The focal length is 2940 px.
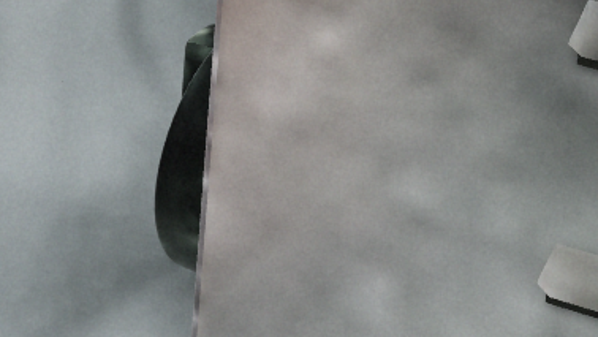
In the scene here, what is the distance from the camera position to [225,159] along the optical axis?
0.316 metres

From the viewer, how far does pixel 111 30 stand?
0.548 m

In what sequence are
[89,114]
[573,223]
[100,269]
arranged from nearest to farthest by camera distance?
1. [573,223]
2. [100,269]
3. [89,114]

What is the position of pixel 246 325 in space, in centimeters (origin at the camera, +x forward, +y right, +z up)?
(32.5, -0.6, -1.7)

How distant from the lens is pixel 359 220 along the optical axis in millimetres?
310

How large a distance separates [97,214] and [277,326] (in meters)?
0.169

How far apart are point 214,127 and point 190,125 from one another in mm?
32

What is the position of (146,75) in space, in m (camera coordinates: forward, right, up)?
(0.533, -0.028, 0.017)

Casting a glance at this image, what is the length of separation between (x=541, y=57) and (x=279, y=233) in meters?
0.042

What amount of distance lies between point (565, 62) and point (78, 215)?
0.210 m

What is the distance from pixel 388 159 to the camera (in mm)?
305

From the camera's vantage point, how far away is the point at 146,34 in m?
0.547

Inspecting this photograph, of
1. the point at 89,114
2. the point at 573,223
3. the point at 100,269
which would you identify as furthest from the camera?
the point at 89,114

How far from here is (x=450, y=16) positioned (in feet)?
0.962

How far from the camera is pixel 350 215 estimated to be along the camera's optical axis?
0.311 m

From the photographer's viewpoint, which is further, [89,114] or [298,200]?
[89,114]

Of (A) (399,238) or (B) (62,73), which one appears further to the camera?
(B) (62,73)

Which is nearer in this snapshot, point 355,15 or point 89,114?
point 355,15

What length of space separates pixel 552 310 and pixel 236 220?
38 millimetres

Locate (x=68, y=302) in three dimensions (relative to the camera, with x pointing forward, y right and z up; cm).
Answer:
(46.4, -3.6, -2.1)

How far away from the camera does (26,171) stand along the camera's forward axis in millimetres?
501

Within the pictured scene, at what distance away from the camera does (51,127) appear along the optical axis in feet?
1.689
